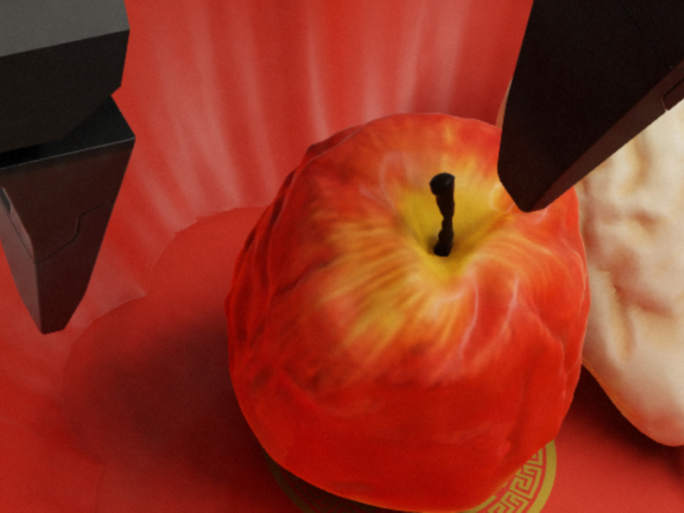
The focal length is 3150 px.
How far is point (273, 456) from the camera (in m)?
0.592
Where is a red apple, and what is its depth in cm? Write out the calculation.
Location: (373, 247)
Endpoints: (374, 505), (439, 112)
Apparent size = √((439 − 374)² + (505 − 112)²) = 398 px
Actual size ≈ 7.4 cm
Distance from the camera = focal length × actual size / apparent size = 3150 × 7.4 / 398 = 58.6 cm
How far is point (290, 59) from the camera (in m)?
0.670
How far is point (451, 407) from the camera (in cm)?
56.8
